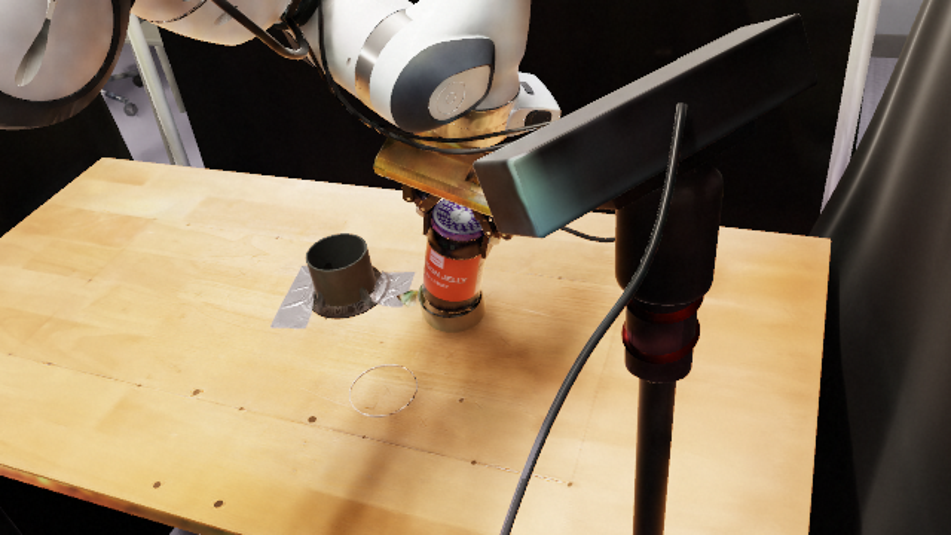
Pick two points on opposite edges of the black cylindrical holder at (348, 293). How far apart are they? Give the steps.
True size ≈ 11.2 cm
Edge pixels: (328, 236), (346, 317)
Size in pixels = √((346 - 328)² + (317 - 236)²) = 83 px
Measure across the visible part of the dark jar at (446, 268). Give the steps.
True size ≈ 6.9 cm
Edge pixels: (423, 267), (482, 272)
Size in pixels = √((482 - 423)² + (272 - 267)²) = 59 px
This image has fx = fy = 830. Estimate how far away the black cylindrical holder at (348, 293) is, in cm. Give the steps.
Distance = focal length × true size / size in pixels = 830 × 11.2 / 83 = 112.0 cm
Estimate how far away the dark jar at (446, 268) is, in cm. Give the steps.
Distance = focal length × true size / size in pixels = 830 × 6.9 / 59 = 97.1 cm
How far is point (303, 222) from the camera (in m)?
1.23
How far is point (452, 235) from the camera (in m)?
0.91
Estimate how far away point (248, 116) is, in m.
1.64
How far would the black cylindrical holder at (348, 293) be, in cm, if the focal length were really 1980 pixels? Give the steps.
Distance = focal length × true size / size in pixels = 1980 × 11.2 / 83 = 267.2 cm
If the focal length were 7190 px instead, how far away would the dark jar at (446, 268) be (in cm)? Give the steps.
Distance = focal length × true size / size in pixels = 7190 × 6.9 / 59 = 840.9 cm
